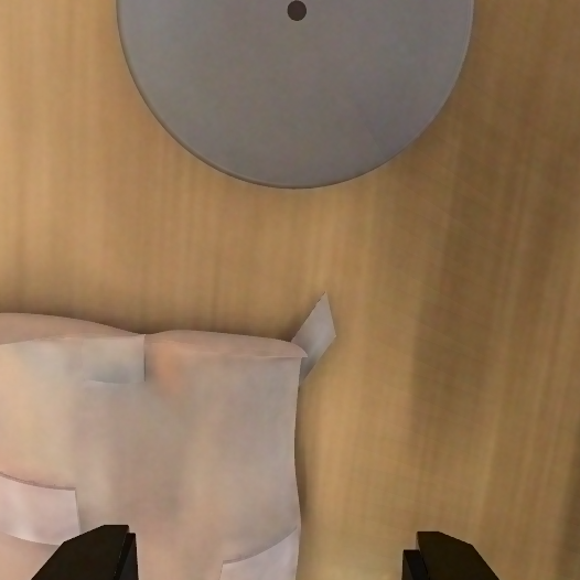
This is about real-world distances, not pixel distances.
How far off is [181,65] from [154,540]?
11.0cm

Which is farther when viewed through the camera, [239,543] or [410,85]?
[239,543]

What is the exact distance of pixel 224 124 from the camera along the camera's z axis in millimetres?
94

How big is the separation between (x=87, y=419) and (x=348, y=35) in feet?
0.321

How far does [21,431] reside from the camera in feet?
0.490

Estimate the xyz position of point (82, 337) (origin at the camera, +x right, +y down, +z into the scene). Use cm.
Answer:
(-4.3, 1.0, 14.7)

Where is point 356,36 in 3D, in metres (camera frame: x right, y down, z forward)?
(0.009, -0.033, 0.091)

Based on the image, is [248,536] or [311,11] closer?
[311,11]

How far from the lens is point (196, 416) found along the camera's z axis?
5.88 inches

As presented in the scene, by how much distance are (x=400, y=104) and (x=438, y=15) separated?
0.47 inches

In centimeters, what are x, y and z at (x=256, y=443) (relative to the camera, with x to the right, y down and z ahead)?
(-0.7, 3.3, 15.3)

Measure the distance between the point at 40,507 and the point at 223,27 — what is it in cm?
11.1

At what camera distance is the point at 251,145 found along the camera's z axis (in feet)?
0.311

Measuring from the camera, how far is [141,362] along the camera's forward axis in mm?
150

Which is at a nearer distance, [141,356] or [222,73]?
[222,73]

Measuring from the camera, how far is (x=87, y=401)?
14.9 centimetres

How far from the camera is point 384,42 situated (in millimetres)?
91

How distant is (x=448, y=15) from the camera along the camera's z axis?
0.091 meters

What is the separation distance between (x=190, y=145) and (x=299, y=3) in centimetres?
2.3

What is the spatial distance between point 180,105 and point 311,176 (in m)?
0.020

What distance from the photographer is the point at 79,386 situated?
0.148 meters
